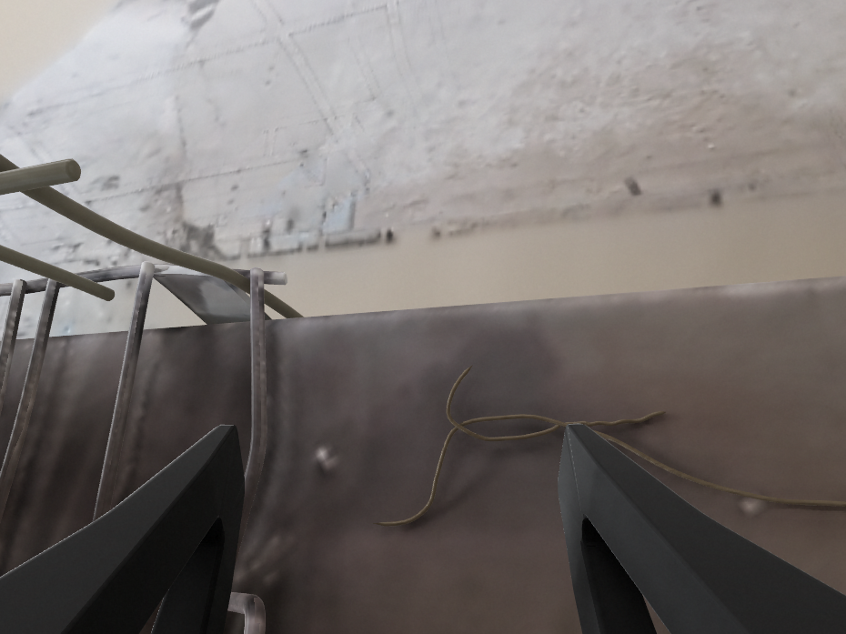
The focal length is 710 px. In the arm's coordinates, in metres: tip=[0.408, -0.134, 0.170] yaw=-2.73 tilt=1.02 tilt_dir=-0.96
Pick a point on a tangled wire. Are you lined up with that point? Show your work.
Tangled wire: pixel (529, 436)
Where the gripper would land if lowered straight down: (531, 557)
Offset right in the picture ~ 0.005 m
Offset up in the picture ~ 0.038 m
Picture right, in the arm's axes = (cos(yaw), sin(yaw)) = (cos(-2.73), sin(-2.73)) = (-0.916, -0.400)
Picture up, in the arm's axes = (-sin(yaw), cos(yaw)) = (0.400, -0.916)
Move = offset right * picture right + offset up * picture up = 0.005 * (-0.916, -0.400) + 0.038 * (0.400, -0.916) = (0.011, -0.037) m
New position = tip + move = (0.408, -0.134) + (0.011, -0.037) = (0.419, -0.171) m
Distance to move = sqrt(0.011**2 + (-0.037)**2) = 0.039 m
Lined up (within 0.02 m)? 0.039 >= 0.02, so no
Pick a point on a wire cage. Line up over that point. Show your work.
Wire cage: pixel (219, 285)
Where the gripper would land if lowered straight down: (531, 557)
Offset right in the picture ~ -0.120 m
Offset up in the picture ~ 0.112 m
Picture right, in the arm's axes = (cos(yaw), sin(yaw)) = (cos(-2.73), sin(-2.73)) = (-0.916, -0.400)
Picture up, in the arm's axes = (-sin(yaw), cos(yaw)) = (0.400, -0.916)
Move = offset right * picture right + offset up * picture up = -0.120 * (-0.916, -0.400) + 0.112 * (0.400, -0.916) = (0.155, -0.055) m
New position = tip + move = (0.408, -0.134) + (0.155, -0.055) = (0.563, -0.189) m
Distance to move = sqrt(0.155**2 + (-0.055)**2) = 0.164 m
Already lined up (within 0.02 m)? 0.164 >= 0.02, so no
